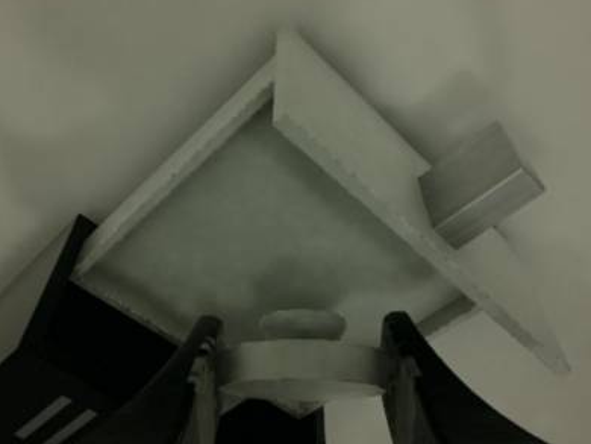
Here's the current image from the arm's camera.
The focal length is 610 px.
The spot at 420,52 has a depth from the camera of 0.161 metres.
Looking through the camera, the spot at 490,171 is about 0.137 metres away.
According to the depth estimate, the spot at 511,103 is 0.171 metres from the camera.
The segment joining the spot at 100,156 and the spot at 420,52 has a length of 0.095 metres.
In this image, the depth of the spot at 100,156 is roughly 0.180 metres.
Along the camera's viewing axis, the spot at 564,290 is 0.213 metres out.
